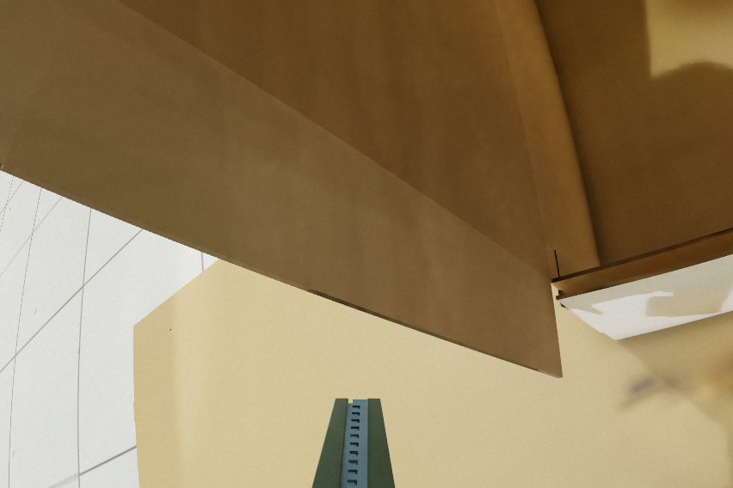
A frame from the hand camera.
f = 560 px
how much do we translate the arm in the plane perpendicular to the gripper's axis to target point 699,166
Answer in metres. Right: 0.186 meters, then up: 0.076 meters
How far does the arm still need to advance before the fingertips are even with point 699,166? Answer in metres. 0.137 meters
